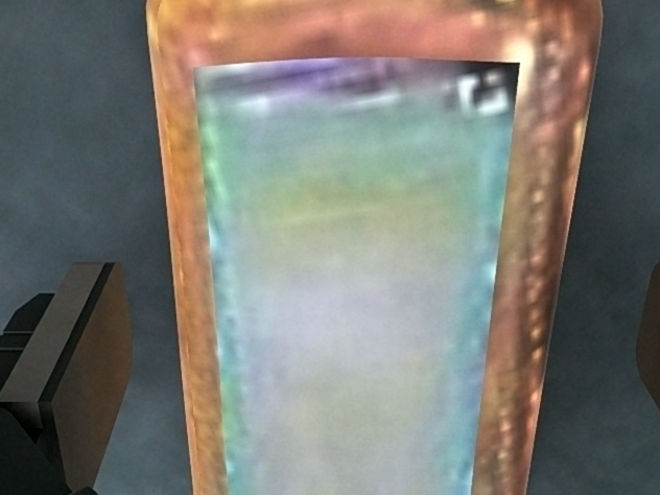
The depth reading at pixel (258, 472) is 130 mm.
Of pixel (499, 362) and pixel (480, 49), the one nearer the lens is pixel (480, 49).
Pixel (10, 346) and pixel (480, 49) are 75 mm apart.
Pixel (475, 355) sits 119 mm from the camera.
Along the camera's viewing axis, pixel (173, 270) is 122 mm out.
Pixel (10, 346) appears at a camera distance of 110 mm.
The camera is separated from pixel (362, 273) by 112 mm.
